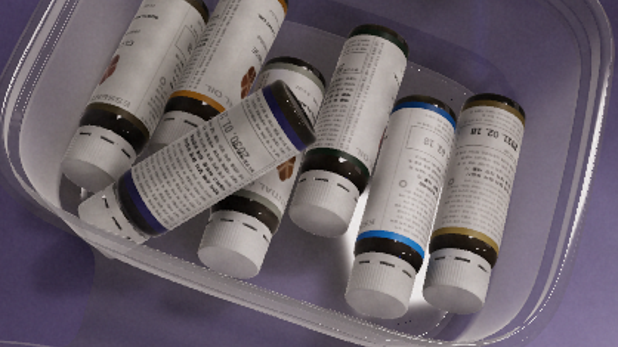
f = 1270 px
far object the spot at (615,114) vs the spot at (286,90):
spot at (615,114)
the small bottle at pixel (352,102) to the spot at (399,164) dist (centimeters):
3
d(the spot at (436,304), the spot at (253,161)) (centimeters):
8
the small bottle at pixel (352,102) distance to camera (centimeters):
44
